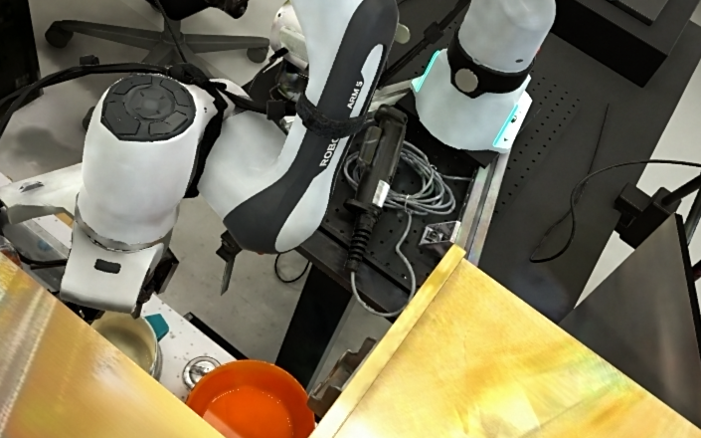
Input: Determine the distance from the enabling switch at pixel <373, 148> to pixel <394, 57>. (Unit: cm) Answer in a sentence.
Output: That's roughly 31.6 centimetres.
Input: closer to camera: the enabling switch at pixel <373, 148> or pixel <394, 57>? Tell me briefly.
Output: Looks like the enabling switch at pixel <373, 148>.
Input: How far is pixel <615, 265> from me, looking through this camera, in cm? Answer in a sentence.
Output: Pixel <615, 265> sits about 199.8 centimetres away.
